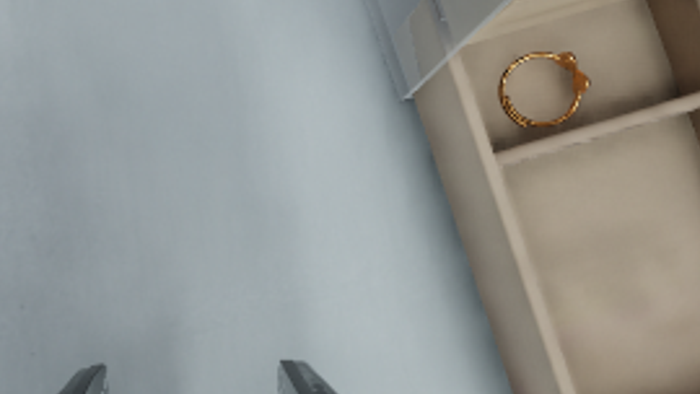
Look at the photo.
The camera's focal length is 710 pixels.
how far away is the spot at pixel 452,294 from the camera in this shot 21 centimeters or so.
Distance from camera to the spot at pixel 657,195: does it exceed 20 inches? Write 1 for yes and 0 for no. 0
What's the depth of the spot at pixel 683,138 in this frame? About 23 centimeters from the camera.
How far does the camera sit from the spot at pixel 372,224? Approximately 21 centimeters.
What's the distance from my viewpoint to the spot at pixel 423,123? Roughly 21 centimeters from the viewpoint.
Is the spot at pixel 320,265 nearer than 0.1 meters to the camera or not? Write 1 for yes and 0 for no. 0
